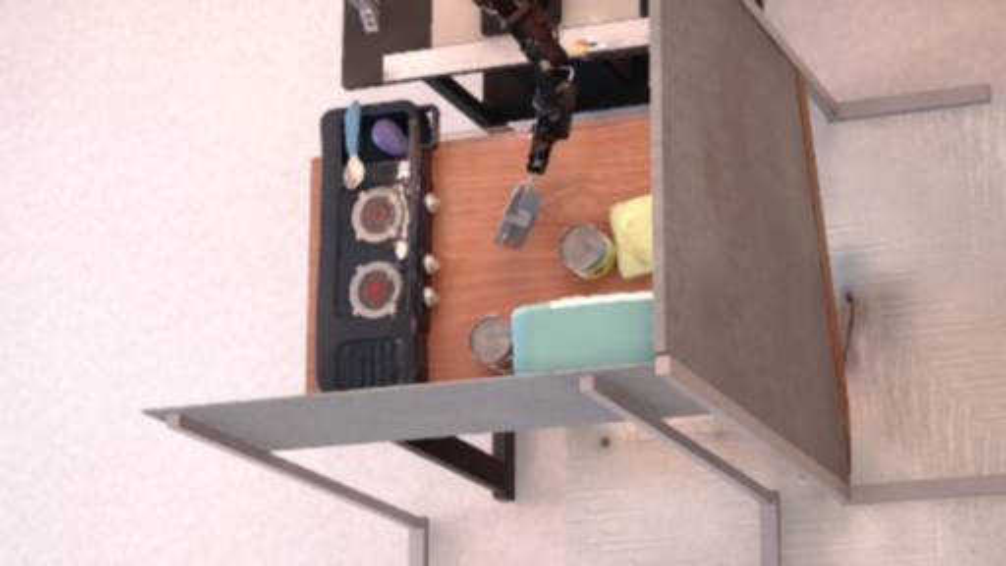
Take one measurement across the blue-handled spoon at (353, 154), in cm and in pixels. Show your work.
True size: about 12.8 cm
Edge pixels: (353, 100), (353, 186)
Apparent size = 186 - 100 = 86 px
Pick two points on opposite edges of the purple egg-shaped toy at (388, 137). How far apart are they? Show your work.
True size: about 6.4 cm
Edge pixels: (375, 124), (406, 155)
Apparent size = sqrt((406 - 375)^2 + (155 - 124)^2) = 44 px
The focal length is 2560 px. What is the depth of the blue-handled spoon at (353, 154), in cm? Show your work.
Distance = focal length * true size / apparent size = 2560 * 12.8 / 86 = 381.0 cm
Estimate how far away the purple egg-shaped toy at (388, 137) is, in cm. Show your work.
Distance = focal length * true size / apparent size = 2560 * 6.4 / 44 = 372.4 cm
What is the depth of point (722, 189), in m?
3.542
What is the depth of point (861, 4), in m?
4.255
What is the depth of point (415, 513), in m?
4.324
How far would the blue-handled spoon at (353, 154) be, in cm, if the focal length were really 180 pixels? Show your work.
Distance = focal length * true size / apparent size = 180 * 12.8 / 86 = 26.8 cm
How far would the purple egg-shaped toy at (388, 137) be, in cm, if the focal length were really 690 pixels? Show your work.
Distance = focal length * true size / apparent size = 690 * 6.4 / 44 = 100.4 cm
